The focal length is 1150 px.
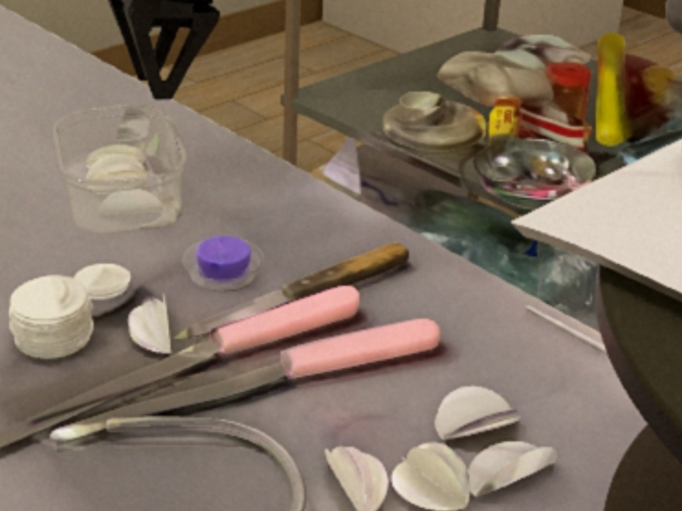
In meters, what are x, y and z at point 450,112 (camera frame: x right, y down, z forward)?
(0.190, -0.250, 2.012)

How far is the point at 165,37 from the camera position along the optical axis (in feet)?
2.922

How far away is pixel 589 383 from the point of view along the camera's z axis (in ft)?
2.463

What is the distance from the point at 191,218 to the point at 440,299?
21.8 cm

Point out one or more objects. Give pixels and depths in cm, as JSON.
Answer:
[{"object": "pink handled knife", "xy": [349, 303], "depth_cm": 79.2}, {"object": "clear box", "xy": [125, 206], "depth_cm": 88.0}]

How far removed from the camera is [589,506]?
25.76 inches

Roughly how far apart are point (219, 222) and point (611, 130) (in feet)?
3.499

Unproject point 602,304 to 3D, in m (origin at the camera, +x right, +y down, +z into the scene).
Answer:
(0.084, 0.016, 0.373)

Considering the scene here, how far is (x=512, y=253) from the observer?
6.271 feet

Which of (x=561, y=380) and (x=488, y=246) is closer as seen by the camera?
(x=561, y=380)

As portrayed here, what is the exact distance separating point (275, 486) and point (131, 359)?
0.153m

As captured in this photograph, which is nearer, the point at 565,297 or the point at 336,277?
the point at 336,277

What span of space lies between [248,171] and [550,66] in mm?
1130

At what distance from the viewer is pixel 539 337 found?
0.792m

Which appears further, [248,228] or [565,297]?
[565,297]

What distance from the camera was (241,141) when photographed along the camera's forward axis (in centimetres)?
103.5

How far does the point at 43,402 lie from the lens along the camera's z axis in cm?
71.3

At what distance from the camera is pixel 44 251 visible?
86.4 cm
